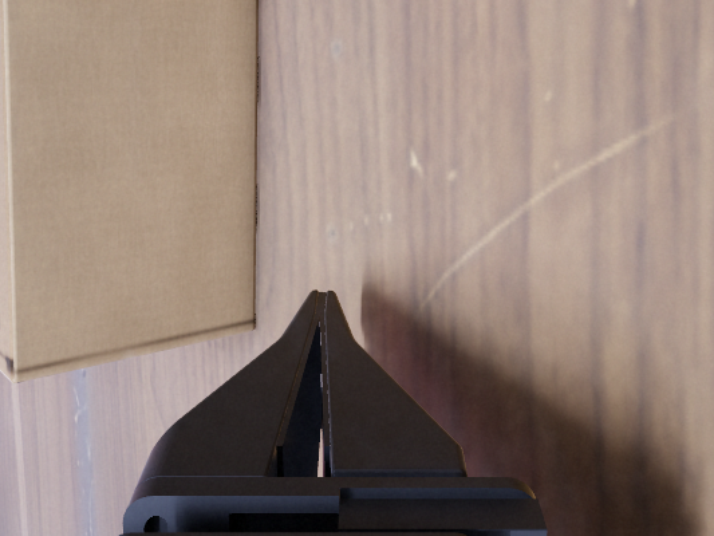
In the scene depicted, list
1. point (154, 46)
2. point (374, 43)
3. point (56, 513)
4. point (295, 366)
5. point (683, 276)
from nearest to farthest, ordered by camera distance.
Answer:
point (683, 276) < point (295, 366) < point (374, 43) < point (154, 46) < point (56, 513)

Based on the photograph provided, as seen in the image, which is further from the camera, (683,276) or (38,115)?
(38,115)

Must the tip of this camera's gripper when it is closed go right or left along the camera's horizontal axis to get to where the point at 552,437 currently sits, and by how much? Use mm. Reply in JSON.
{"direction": "right", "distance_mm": 46}

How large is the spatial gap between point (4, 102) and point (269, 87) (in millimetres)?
69

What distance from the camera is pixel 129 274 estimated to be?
9.54 inches

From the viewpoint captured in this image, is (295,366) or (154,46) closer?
(295,366)

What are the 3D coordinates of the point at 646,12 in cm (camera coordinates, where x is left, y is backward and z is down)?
(-4.8, -15.4, -4.3)

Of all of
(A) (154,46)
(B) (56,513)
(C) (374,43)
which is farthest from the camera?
(B) (56,513)

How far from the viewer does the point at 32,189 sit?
0.733ft

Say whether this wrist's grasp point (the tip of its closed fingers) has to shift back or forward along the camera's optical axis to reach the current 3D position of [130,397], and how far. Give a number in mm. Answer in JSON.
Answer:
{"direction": "forward", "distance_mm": 138}

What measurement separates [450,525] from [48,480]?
36.4cm

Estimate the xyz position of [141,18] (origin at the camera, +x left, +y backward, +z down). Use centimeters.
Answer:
(5.4, -23.2, -6.2)

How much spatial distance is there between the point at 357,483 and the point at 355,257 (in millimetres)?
97

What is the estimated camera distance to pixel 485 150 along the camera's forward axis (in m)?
0.19

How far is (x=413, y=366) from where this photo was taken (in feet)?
0.70

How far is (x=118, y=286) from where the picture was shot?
24.1cm

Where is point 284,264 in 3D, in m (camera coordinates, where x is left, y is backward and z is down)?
(0.020, -0.254, -0.001)

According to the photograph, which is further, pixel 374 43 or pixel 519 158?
pixel 374 43

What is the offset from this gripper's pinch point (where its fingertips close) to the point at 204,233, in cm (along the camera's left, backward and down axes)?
(3.4, -3.9, -2.0)

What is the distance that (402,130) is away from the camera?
20.8 centimetres

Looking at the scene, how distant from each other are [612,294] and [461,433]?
53mm

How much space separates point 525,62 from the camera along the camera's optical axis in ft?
0.58

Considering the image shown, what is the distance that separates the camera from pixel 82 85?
0.741ft

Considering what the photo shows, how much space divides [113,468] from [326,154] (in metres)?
0.20

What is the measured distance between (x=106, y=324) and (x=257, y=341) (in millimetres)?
47

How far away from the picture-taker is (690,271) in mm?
152

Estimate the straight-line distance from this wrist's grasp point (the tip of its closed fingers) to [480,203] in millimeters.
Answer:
48
